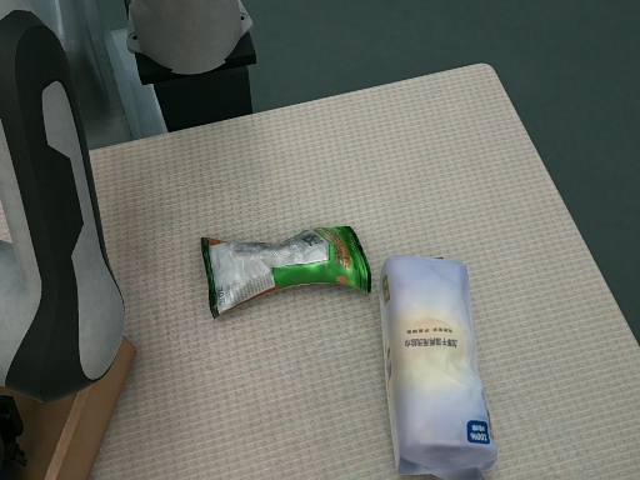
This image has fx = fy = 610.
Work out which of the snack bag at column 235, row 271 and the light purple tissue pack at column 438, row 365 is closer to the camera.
the light purple tissue pack
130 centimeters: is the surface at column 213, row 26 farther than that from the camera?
no
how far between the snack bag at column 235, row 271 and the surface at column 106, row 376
18.6 centimeters
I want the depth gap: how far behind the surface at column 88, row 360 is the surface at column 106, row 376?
23.2 centimeters
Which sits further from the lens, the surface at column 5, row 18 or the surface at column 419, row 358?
the surface at column 419, row 358
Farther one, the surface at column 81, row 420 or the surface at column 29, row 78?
the surface at column 81, row 420
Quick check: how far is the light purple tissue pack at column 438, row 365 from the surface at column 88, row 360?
35.0 centimeters
